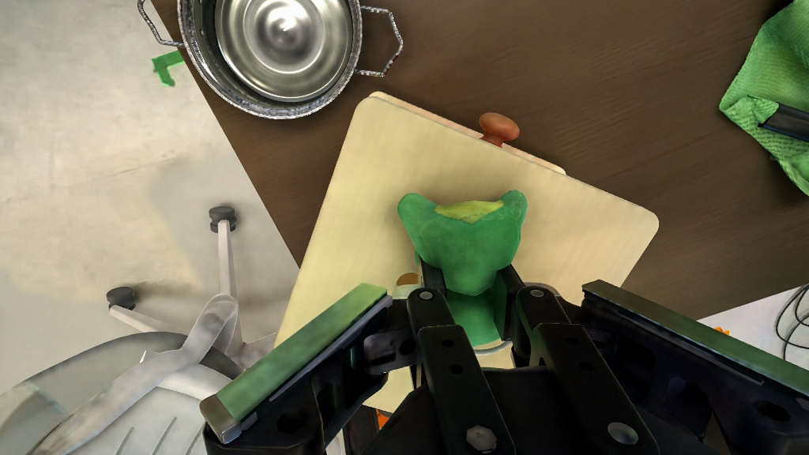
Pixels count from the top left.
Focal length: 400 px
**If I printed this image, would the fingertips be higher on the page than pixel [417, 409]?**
yes

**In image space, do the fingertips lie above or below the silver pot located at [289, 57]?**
below

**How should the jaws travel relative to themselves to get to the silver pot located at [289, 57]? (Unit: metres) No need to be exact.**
0.09 m left, 0.09 m up, 0.12 m forward

